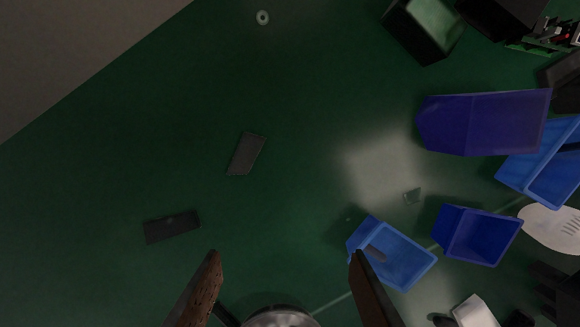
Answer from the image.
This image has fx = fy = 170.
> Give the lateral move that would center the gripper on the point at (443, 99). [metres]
0.238 to the right
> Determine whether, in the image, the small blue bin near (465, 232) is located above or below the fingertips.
above
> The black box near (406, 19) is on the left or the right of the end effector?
right
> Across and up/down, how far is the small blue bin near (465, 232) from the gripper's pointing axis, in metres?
0.365 to the right, then 0.141 down
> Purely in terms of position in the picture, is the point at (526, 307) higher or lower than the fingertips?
lower
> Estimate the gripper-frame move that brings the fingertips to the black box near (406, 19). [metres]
0.156 to the right, then 0.212 up, then 0.182 forward
